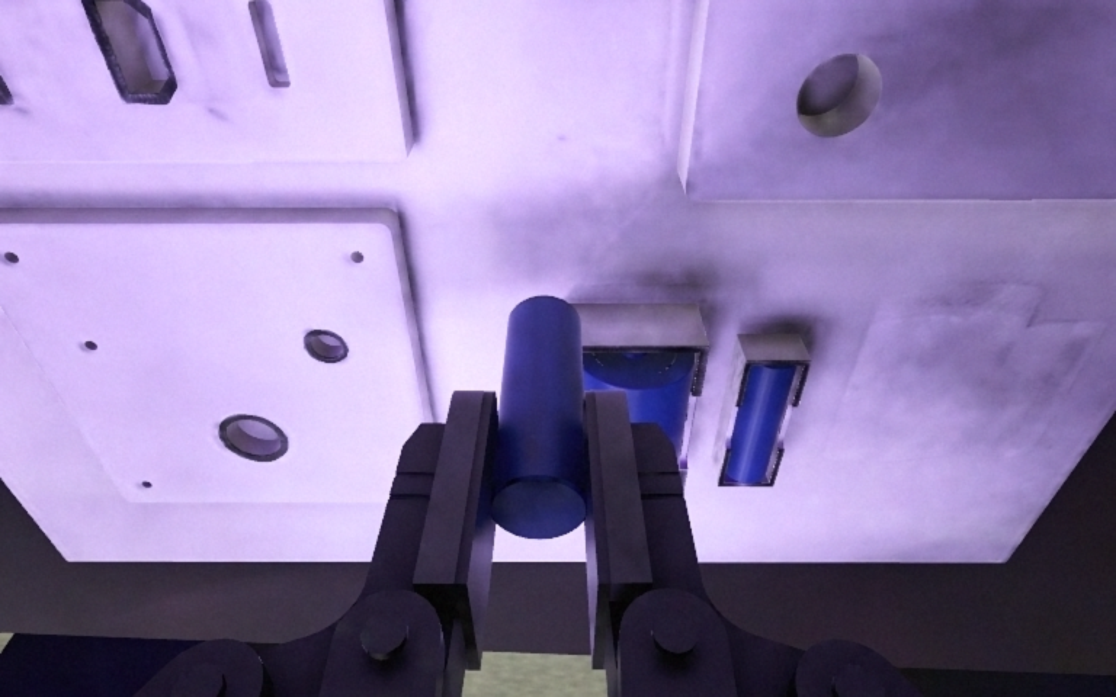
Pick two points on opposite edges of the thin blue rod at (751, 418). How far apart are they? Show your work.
True span: about 1.3 cm
Edges: (736, 414), (778, 427)
Span in pixels = sqrt((778 - 736)^2 + (427 - 414)^2) = 44 px
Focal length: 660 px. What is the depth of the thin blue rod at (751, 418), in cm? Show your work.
Distance from the camera = focal length * true span / span in pixels = 660 * 1.3 / 44 = 19.5 cm
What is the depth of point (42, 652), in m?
0.389
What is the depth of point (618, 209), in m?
0.171
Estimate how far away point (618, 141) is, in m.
0.160
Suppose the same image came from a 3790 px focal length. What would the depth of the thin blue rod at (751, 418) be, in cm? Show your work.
Distance from the camera = focal length * true span / span in pixels = 3790 * 1.3 / 44 = 112.0 cm
